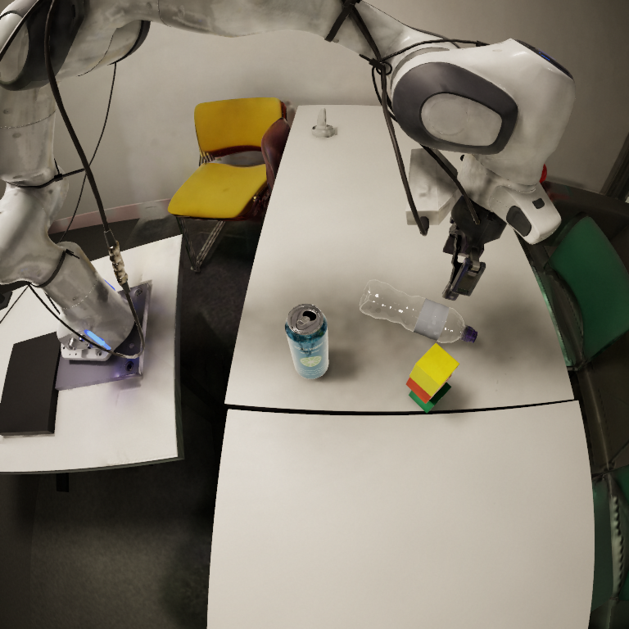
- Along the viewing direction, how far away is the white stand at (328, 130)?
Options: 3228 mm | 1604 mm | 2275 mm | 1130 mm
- 1130 mm
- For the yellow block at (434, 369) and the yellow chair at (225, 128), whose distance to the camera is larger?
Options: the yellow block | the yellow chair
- the yellow chair
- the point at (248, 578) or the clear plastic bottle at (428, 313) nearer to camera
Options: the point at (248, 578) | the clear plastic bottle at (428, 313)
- the point at (248, 578)
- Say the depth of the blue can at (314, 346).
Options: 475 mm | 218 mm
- 475 mm
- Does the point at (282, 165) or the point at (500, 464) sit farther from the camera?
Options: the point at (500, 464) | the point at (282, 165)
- the point at (282, 165)
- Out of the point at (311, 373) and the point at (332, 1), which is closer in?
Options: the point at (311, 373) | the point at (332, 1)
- the point at (332, 1)
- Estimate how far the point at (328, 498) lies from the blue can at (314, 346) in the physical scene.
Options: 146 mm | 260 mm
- 260 mm
